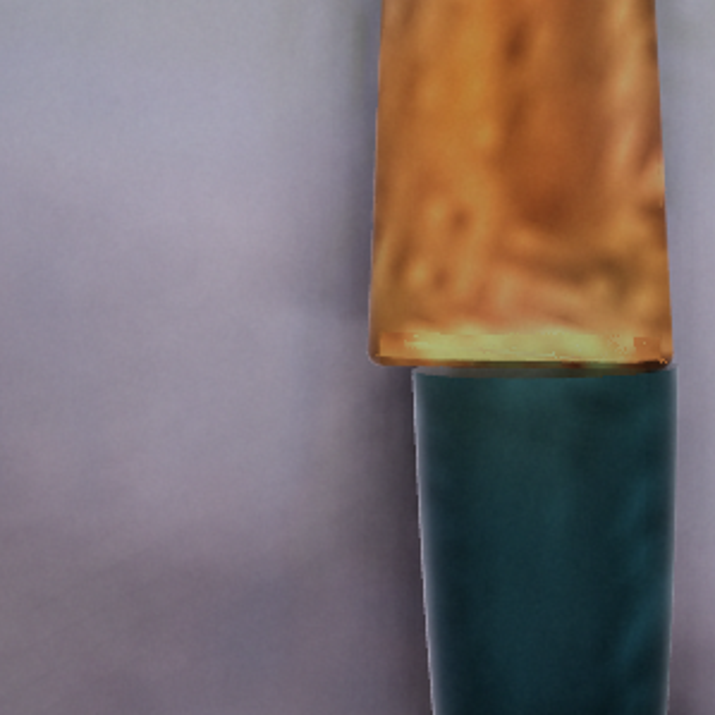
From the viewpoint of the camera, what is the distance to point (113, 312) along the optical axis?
0.626ft

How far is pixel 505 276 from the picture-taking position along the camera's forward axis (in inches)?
6.35

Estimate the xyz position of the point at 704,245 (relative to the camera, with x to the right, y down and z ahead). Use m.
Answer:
(0.039, -0.013, 0.184)

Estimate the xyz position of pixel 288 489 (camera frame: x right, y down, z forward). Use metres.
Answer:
(-0.008, 0.015, 0.193)

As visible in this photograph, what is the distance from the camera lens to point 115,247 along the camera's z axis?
0.190 m

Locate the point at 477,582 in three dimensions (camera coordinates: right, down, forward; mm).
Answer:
(12, 22, 163)

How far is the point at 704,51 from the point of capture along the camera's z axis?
180mm

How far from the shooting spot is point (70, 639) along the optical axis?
0.650 feet

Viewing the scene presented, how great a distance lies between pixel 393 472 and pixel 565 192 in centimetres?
4.6

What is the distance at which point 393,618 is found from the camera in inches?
7.64

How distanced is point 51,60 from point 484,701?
0.085m

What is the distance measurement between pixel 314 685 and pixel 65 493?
0.037 metres

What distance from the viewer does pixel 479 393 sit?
0.527 ft

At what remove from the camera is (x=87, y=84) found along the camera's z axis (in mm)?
187

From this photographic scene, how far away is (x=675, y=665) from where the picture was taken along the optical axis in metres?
0.192
